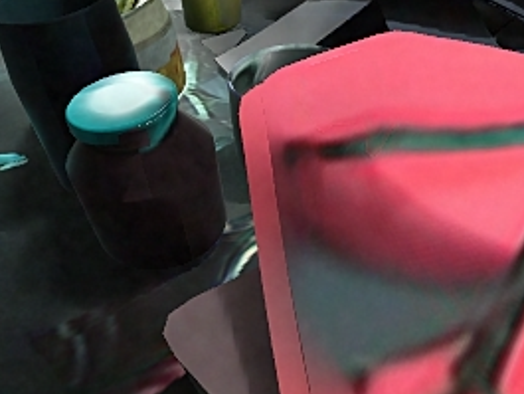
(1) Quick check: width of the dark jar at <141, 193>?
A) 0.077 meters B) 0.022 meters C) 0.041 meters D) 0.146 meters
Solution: A
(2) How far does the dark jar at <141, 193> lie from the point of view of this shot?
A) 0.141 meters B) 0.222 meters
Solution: B
